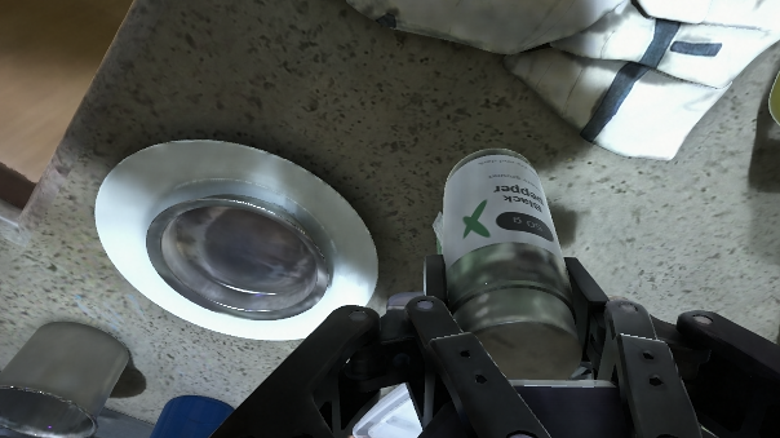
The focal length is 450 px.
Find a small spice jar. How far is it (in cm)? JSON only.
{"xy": [488, 237], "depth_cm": 14.9}
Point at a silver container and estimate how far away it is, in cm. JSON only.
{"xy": [83, 362], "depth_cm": 43.8}
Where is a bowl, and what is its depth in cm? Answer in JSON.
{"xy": [213, 255], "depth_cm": 38.4}
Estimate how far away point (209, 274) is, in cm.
40.2
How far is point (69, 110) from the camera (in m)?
0.499
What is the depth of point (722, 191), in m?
0.344
